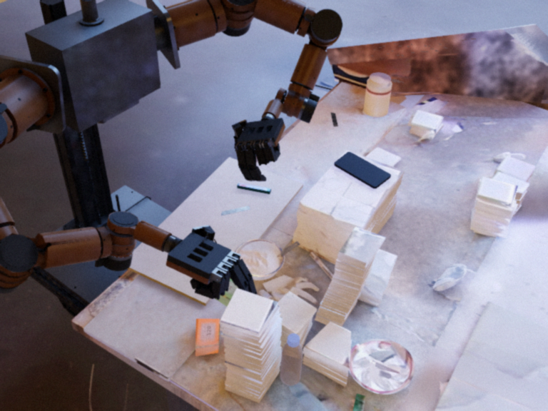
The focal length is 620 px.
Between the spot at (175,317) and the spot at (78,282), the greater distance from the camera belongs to the spot at (78,282).
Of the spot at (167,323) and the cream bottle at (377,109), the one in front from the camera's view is the spot at (167,323).
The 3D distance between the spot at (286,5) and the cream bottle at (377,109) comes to two feet.
